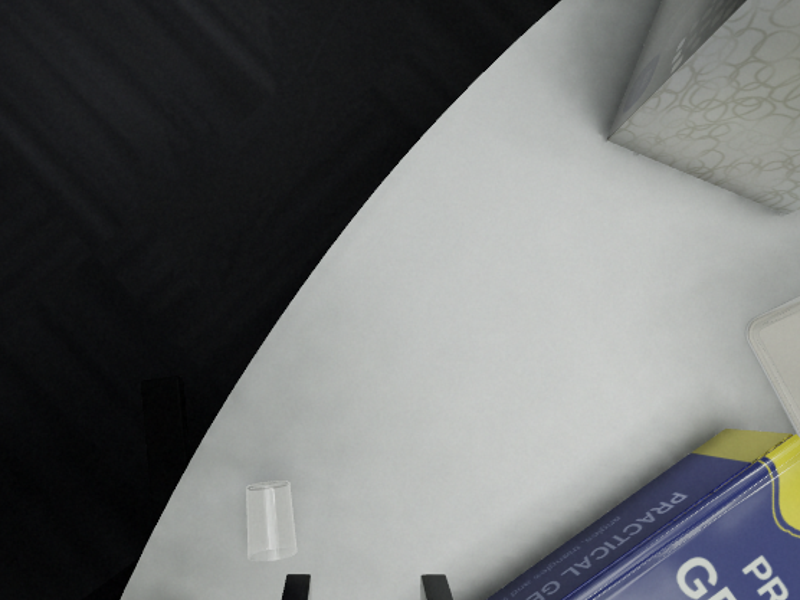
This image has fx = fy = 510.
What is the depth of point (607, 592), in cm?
22.8
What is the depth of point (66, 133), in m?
1.047
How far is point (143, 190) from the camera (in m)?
1.035
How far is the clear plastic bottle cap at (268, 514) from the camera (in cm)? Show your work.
True size ~ 3.6 cm
Edges: (265, 482), (273, 560)
Apparent size = sqrt((273 - 265)**2 + (560 - 482)**2) = 78 px
Distance from the camera = focal length * true size / apparent size = 510 * 3.6 / 78 = 23.5 cm
